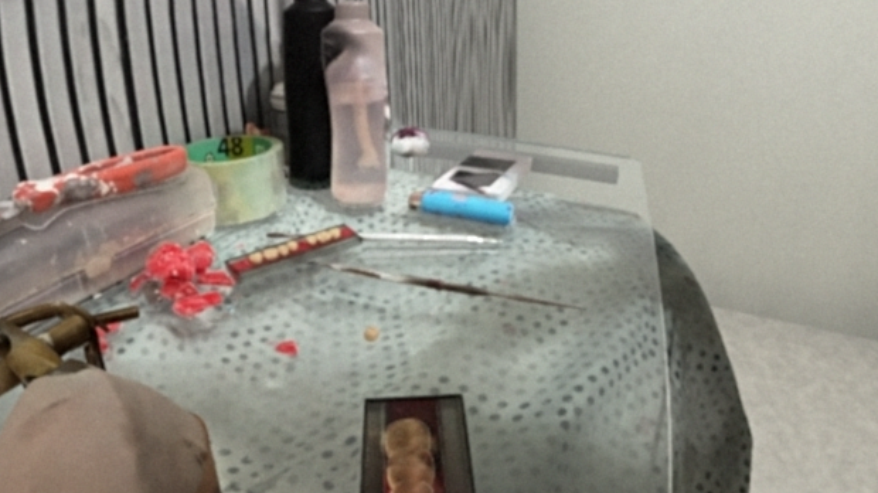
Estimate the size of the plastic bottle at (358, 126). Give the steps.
Real size ≈ 15.5 cm
Endpoints: (350, 1), (364, 208)
Size in the image = sqrt((364 - 350)^2 + (208 - 1)^2) = 207 px
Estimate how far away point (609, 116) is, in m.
1.708
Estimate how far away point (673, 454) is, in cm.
23.7
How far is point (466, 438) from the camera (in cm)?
9.6
